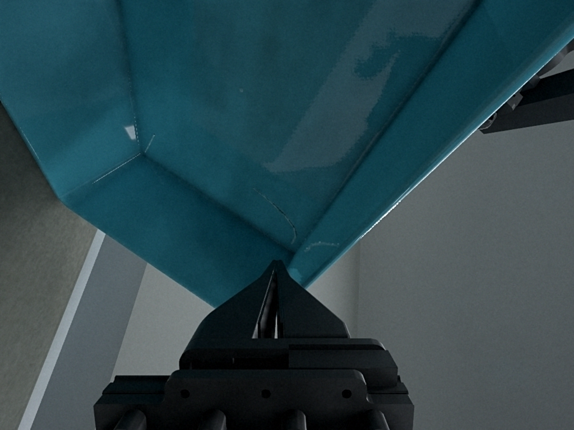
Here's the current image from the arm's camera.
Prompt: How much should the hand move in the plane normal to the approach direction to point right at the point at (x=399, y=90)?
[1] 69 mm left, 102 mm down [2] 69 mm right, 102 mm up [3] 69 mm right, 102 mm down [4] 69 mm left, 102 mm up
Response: [2] 69 mm right, 102 mm up

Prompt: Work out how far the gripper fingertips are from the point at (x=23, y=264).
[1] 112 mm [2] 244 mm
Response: [2] 244 mm

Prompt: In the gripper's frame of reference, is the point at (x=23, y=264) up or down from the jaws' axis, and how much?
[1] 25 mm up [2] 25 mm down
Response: [2] 25 mm down

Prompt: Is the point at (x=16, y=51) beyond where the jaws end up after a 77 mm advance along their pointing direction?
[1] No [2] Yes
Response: [1] No

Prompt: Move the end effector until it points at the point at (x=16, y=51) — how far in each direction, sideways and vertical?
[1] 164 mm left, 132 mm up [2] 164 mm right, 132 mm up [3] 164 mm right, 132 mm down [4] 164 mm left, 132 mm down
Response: [1] 164 mm left, 132 mm up

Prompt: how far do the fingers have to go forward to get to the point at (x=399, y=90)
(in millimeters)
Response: 10 mm

